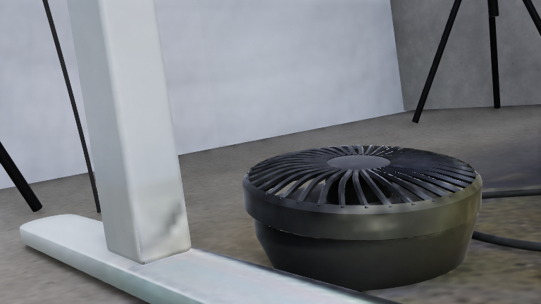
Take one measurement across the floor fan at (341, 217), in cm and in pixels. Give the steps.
Actual size ≈ 17.8 cm
Edges: (252, 217), (477, 217)
Apparent size = 477 - 252 = 225 px
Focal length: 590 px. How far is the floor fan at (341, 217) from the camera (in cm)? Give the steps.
Depth = focal length · actual size / apparent size = 590 · 17.8 / 225 = 46.7 cm
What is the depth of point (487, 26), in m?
1.850
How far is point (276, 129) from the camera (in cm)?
186.2
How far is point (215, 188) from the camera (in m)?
1.014
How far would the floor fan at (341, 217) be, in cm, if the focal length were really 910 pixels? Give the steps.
Depth = focal length · actual size / apparent size = 910 · 17.8 / 225 = 72.0 cm
